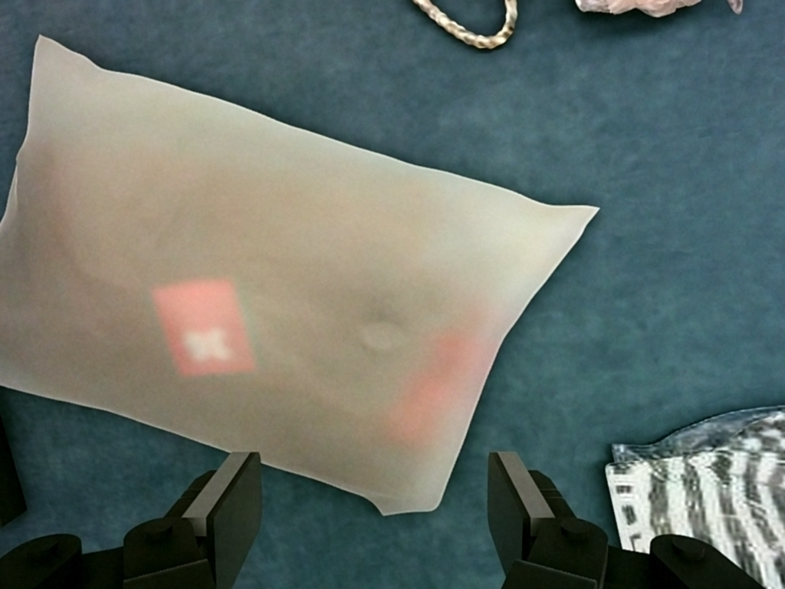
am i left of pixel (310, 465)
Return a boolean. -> False
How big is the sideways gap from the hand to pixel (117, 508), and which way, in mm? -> Left by 197 mm.
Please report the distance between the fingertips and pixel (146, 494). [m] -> ~0.316 m.
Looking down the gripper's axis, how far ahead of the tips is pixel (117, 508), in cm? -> ~23.6 cm.
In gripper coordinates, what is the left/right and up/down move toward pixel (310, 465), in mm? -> Left by 47 mm, then down by 78 mm.
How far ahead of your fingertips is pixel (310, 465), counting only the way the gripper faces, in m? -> ~0.190 m.
